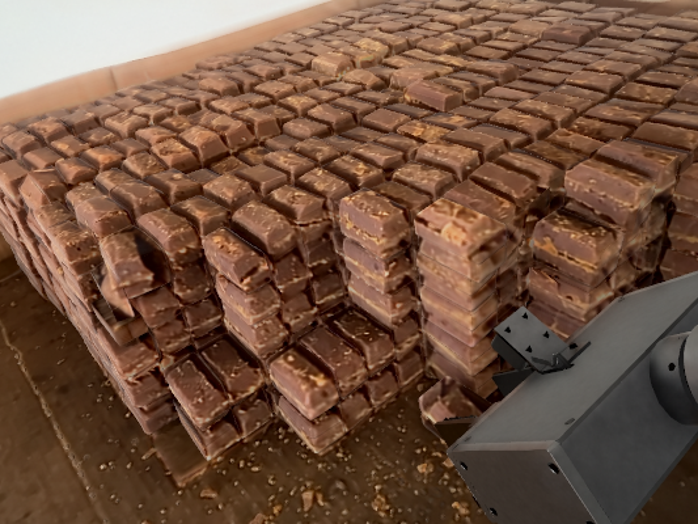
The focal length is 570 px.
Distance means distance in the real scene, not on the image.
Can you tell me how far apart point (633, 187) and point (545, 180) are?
6.1cm

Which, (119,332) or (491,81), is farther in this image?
(491,81)

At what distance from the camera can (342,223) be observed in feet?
1.46

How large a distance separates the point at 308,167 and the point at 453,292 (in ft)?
0.54

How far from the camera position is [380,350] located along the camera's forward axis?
450mm

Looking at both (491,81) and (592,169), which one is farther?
(491,81)

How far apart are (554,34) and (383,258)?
0.44 metres

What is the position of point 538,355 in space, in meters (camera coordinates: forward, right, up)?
(0.322, 0.107, -0.053)

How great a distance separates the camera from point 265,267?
1.391 ft

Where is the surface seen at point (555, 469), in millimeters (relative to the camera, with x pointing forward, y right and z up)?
(226, 82, -82)

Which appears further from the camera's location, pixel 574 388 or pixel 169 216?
pixel 169 216

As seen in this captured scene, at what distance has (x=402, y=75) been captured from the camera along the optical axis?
0.62m

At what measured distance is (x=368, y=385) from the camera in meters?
0.46

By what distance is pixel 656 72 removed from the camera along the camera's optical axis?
54.6 centimetres

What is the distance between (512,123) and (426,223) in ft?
0.52

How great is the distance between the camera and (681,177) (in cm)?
41.0

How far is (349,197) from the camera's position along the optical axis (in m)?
0.44
